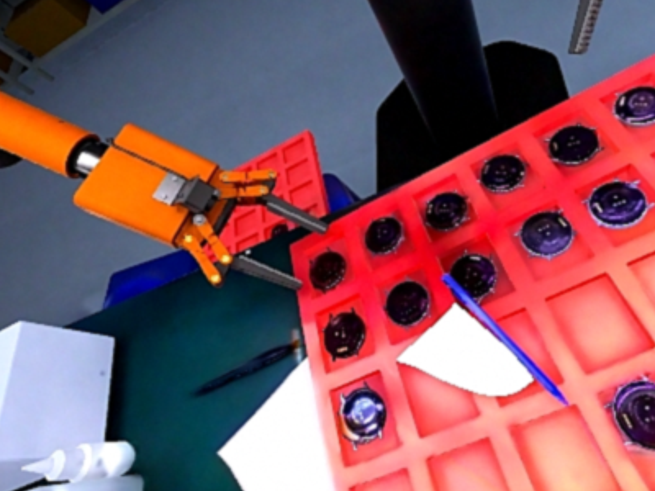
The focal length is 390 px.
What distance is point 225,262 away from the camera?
37.0cm

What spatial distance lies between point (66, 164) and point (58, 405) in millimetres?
272

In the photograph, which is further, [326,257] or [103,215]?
[326,257]

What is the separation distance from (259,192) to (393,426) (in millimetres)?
245

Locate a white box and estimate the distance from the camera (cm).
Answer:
[48,398], 47.5 cm

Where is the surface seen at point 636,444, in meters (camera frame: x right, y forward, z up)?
(0.208, 0.228, -0.134)

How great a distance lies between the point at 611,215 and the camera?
28.2 centimetres

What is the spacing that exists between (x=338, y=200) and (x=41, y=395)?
559 mm

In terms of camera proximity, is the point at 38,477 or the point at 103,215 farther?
the point at 38,477

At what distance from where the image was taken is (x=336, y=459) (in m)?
0.327

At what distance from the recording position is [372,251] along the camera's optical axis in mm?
399

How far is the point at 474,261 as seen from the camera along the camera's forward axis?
33.1 cm

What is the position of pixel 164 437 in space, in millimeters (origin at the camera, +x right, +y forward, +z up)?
(-172, 471, -211)

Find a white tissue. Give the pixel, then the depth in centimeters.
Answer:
(465, 344), 30.0 centimeters

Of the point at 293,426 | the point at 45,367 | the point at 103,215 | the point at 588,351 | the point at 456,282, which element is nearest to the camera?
the point at 588,351

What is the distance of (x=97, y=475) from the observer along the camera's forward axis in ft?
1.456

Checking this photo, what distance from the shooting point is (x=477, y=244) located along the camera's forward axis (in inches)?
13.61

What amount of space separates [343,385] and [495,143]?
278 mm

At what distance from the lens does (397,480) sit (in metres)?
0.305
